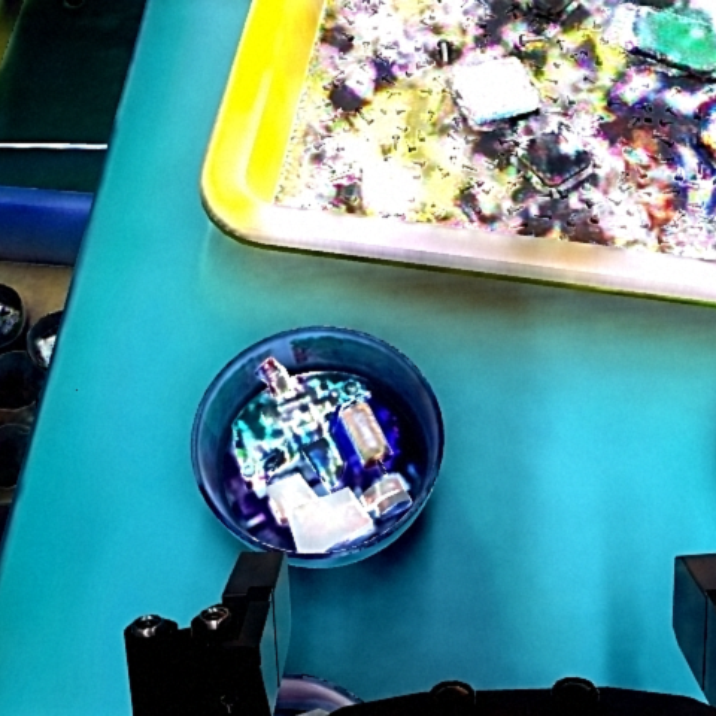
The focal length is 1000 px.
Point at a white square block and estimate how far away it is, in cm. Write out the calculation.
Position in the image: (506, 81)
Opposite edges: (463, 100), (530, 80)
Apparent size = sqrt((530 - 463)^2 + (100 - 80)^2) = 70 px
True size ≈ 2.3 cm
Depth = focal length * true size / apparent size = 1000 * 2.3 / 70 = 32.9 cm
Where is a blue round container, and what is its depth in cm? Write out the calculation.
Position in the image: (282, 431)
Opposite edges: (231, 532), (407, 356)
Apparent size = sqrt((407 - 231)^2 + (532 - 356)^2) = 249 px
True size ≈ 6.2 cm
Depth = focal length * true size / apparent size = 1000 * 6.2 / 249 = 24.9 cm
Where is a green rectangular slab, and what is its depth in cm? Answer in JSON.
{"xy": [645, 41], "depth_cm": 33.6}
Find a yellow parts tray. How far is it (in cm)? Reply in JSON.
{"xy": [264, 48], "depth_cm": 31.1}
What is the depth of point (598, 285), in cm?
27.4
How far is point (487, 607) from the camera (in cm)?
25.8
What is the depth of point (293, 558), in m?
0.232
